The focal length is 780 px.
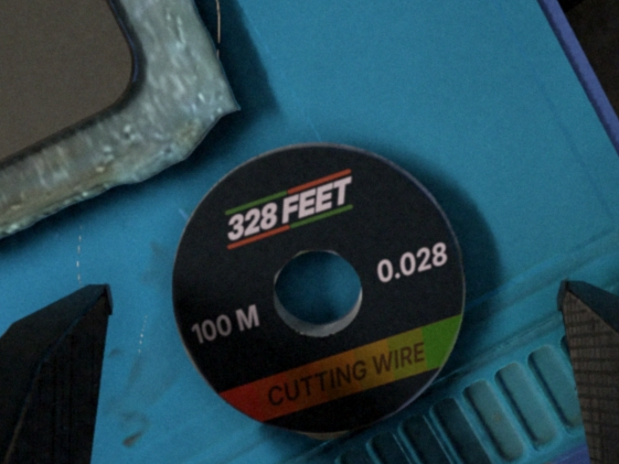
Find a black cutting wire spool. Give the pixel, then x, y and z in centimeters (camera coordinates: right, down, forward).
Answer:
(408, 262), at (1.6, 0.5, 13.0)

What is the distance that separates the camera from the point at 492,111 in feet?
0.451

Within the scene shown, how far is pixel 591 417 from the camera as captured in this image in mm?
107

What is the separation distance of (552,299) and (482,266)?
0.014m

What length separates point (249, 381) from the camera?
0.433 ft

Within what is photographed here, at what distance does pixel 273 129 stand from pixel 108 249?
0.121 feet

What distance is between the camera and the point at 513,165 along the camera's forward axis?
13.9cm

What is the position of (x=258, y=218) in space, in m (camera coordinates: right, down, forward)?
(-0.008, -0.002, 0.129)

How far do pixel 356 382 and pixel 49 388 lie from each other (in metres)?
0.057

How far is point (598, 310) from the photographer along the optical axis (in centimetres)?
10.5

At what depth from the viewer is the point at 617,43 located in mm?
234

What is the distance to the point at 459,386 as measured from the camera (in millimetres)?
143

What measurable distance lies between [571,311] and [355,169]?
0.040 meters

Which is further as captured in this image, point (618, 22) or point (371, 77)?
point (618, 22)

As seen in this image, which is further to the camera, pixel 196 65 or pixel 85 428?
pixel 196 65

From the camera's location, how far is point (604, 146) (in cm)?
13.7

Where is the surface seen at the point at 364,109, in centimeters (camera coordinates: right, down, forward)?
(1.0, -2.1, 13.7)

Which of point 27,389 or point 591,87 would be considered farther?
point 591,87
